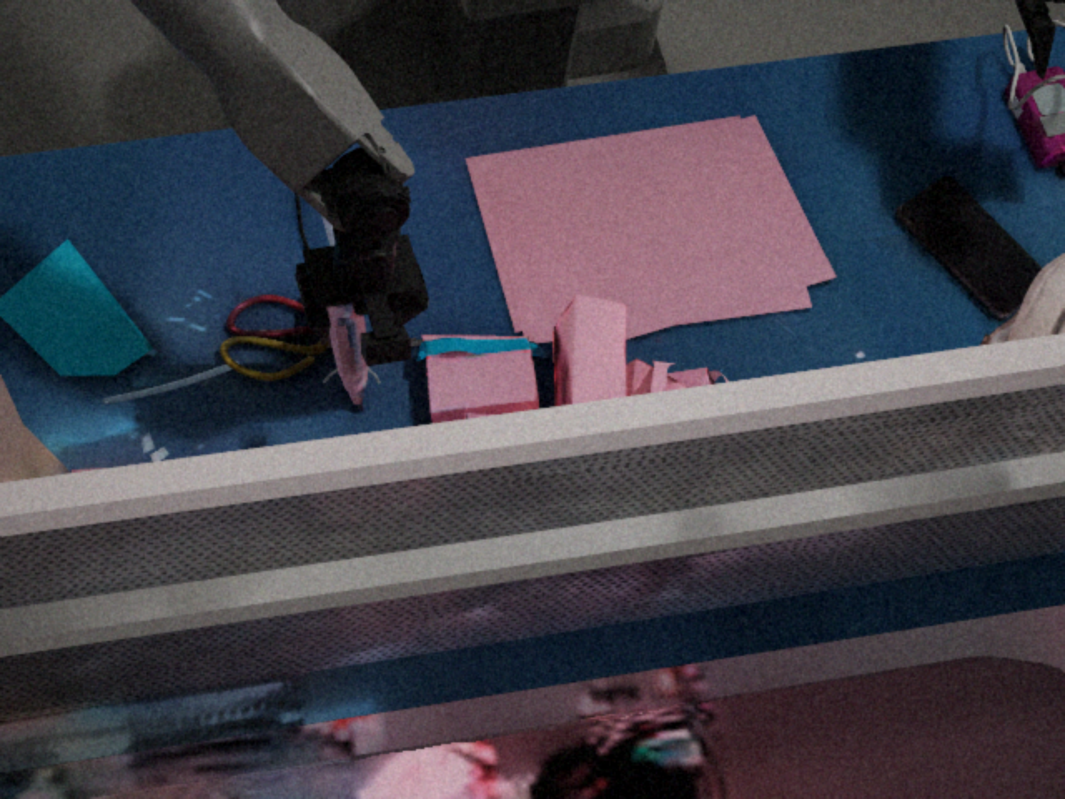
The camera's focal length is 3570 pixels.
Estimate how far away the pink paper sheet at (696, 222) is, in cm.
377.8
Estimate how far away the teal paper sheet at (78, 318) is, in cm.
360.7
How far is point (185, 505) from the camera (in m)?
2.851
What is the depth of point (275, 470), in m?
2.848
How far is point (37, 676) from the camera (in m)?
3.198
